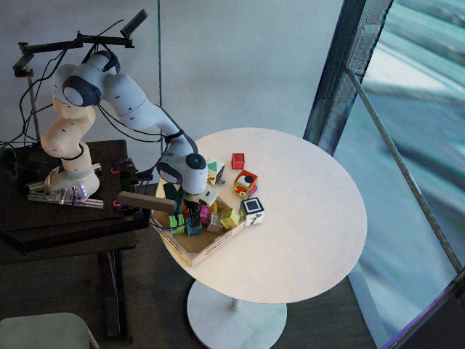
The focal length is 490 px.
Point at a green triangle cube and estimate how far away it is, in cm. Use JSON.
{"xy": [214, 164], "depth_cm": 210.4}
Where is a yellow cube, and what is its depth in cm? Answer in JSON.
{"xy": [228, 222], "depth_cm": 193.4}
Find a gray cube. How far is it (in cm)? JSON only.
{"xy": [212, 225], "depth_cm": 194.6}
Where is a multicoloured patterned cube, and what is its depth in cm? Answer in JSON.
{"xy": [243, 180], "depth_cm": 206.2}
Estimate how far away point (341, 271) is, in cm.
192.9
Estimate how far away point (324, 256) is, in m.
1.965
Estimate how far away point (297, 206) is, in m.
2.109
